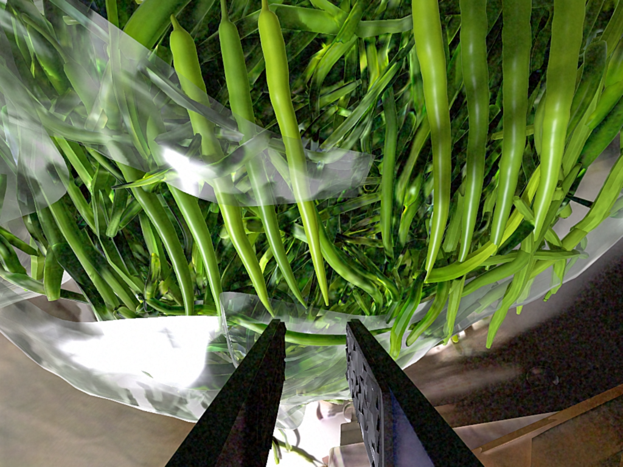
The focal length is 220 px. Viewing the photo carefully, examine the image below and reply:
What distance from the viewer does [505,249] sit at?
0.622 ft

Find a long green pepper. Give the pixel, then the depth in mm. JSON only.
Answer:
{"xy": [559, 50], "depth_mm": 146}

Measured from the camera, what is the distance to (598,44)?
0.484 ft

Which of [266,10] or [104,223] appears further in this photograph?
[104,223]

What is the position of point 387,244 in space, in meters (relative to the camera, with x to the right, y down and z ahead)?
(0.064, 0.009, 0.188)

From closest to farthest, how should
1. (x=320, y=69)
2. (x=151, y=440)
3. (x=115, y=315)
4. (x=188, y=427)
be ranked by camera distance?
(x=320, y=69) → (x=115, y=315) → (x=151, y=440) → (x=188, y=427)

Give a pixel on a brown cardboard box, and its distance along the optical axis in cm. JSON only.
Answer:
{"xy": [517, 455], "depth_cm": 25.3}

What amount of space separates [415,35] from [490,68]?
66 millimetres

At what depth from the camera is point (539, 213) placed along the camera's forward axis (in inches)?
7.12

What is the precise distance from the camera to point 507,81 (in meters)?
0.151

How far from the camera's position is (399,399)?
1.82 inches

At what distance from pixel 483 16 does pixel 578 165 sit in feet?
0.508

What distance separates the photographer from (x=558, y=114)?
155mm

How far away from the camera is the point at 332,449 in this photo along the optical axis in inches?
13.91

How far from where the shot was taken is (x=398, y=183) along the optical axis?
7.03 inches

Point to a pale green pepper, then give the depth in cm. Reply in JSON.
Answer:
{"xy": [278, 55], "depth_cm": 13.1}

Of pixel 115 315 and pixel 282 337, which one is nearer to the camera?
pixel 282 337

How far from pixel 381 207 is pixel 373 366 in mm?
141

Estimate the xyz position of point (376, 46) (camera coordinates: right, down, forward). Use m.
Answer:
(0.046, -0.132, 0.159)

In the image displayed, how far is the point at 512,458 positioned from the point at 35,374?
78.6cm
